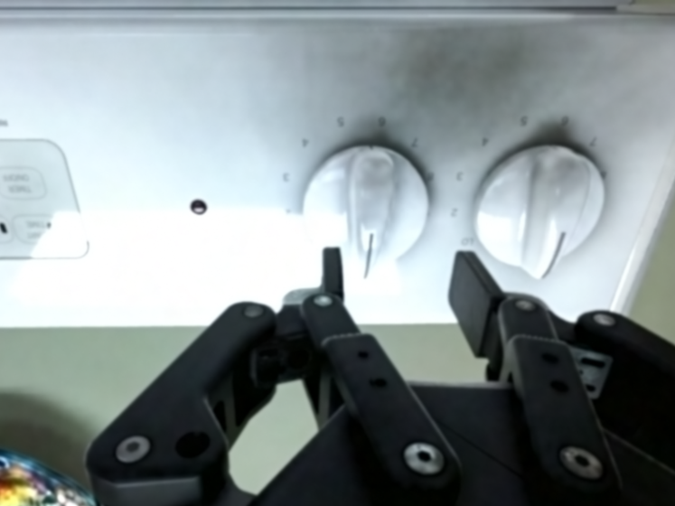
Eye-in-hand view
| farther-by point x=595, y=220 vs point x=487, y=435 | 112 millimetres. |
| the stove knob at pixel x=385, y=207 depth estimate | 169 millimetres. |
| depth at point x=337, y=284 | 135 millimetres. |
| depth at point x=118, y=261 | 201 millimetres. |
